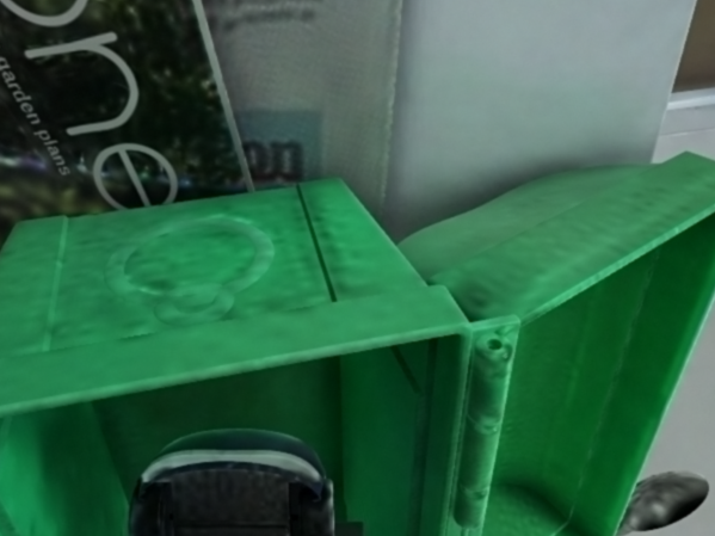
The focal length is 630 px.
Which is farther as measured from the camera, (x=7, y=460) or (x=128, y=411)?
(x=128, y=411)

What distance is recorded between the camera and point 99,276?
0.340 ft

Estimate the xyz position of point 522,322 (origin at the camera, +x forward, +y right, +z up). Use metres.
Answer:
(0.093, 0.024, -0.008)

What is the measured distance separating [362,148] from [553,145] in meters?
0.046

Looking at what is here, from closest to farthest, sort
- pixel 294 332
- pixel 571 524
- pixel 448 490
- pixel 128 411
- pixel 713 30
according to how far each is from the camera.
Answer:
pixel 294 332 → pixel 448 490 → pixel 128 411 → pixel 571 524 → pixel 713 30

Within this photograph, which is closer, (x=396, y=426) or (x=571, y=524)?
(x=396, y=426)

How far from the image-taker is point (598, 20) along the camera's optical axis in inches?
5.15

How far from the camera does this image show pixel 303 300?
0.313 ft

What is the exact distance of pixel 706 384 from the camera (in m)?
0.443

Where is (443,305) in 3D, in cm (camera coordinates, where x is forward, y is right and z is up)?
(9.0, 1.2, -0.5)

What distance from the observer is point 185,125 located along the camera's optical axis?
121 mm

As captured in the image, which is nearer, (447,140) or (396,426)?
(396,426)

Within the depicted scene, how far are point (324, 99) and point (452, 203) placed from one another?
4.4 centimetres

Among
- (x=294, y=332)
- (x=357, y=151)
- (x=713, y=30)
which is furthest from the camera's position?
(x=713, y=30)

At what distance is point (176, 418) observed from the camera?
15.9 cm

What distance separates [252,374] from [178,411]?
21 millimetres

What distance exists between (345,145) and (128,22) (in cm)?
4.7

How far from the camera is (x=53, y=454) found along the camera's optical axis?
0.387 ft

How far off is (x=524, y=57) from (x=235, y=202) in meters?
0.067

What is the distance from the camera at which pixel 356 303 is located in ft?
0.297

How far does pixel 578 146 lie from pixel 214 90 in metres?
0.083

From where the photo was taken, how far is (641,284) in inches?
6.15

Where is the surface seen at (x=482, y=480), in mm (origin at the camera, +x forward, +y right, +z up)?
(103, 21, -35)
